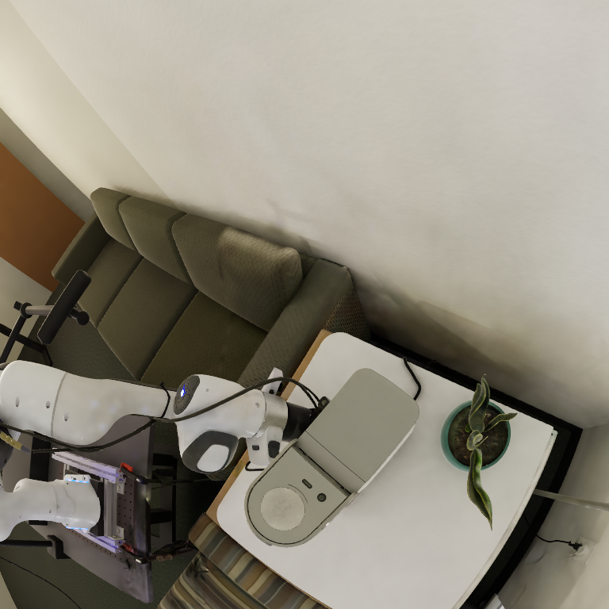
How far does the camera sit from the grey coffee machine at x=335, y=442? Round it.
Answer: 15 inches
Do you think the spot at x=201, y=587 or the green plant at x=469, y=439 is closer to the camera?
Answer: the green plant at x=469, y=439
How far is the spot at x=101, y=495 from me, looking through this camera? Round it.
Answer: 25 inches
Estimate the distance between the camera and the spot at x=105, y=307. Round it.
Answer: 61 inches
